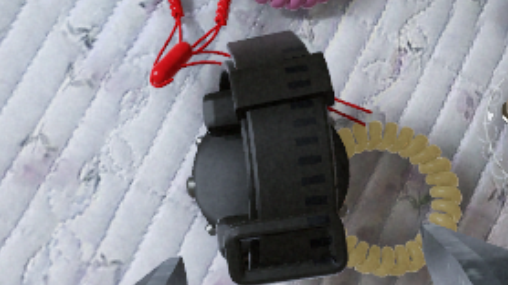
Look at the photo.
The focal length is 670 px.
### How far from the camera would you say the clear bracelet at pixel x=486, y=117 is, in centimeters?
23.4 centimeters

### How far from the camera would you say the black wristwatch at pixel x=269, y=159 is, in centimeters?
16.4 centimeters

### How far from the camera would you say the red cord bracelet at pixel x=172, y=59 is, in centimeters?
21.0 centimeters

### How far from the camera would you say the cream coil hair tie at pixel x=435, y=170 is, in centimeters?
22.6 centimeters

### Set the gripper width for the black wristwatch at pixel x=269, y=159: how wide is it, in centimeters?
4.9 centimeters

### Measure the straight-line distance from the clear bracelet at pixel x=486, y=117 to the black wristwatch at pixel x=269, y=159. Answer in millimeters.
106 millimeters

